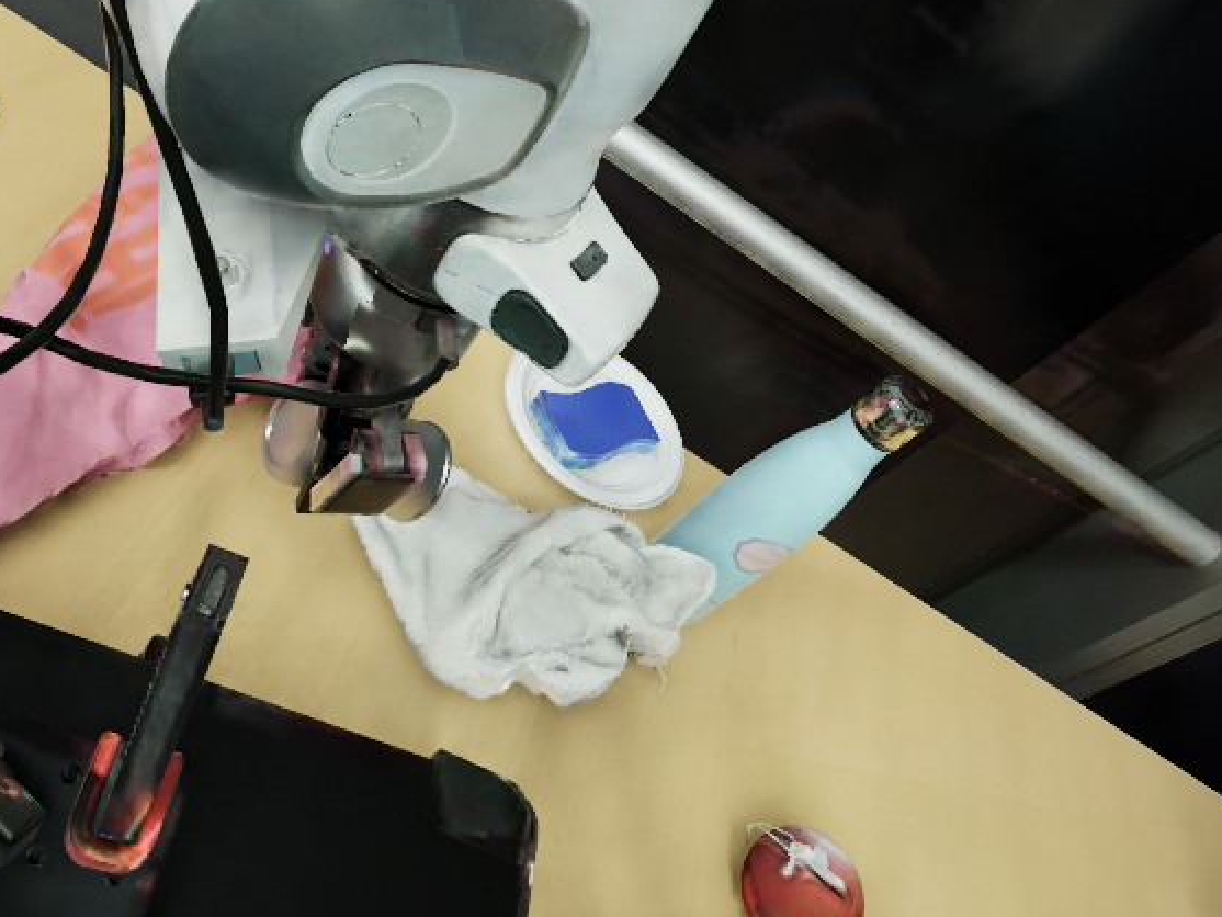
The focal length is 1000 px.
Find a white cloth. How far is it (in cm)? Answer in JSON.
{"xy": [567, 593], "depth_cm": 67.2}
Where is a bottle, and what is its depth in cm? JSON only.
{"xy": [729, 527], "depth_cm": 67.2}
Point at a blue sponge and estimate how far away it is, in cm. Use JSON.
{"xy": [615, 413], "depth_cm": 83.0}
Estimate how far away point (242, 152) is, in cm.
24.0
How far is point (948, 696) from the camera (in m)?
0.877
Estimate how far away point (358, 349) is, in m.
0.397
